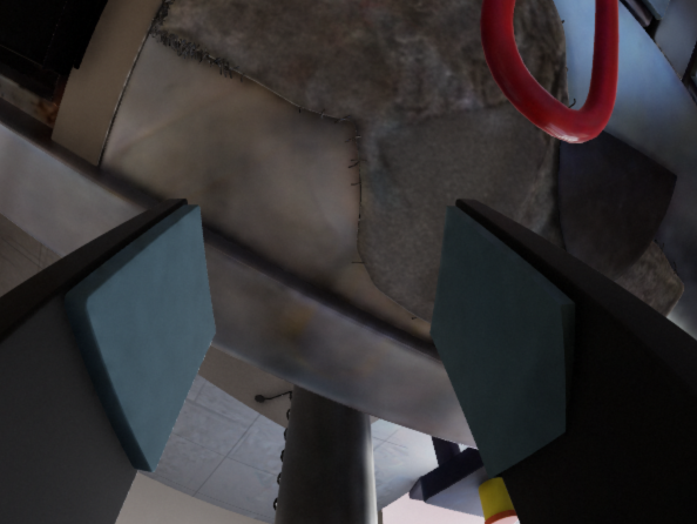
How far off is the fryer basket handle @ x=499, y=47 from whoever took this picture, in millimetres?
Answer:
Approximately 58 millimetres.
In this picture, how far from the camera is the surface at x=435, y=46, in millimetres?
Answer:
Somewhere near 169 millimetres.
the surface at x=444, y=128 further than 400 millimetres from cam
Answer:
No.
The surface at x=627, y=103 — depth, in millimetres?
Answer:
189 millimetres, roughly.
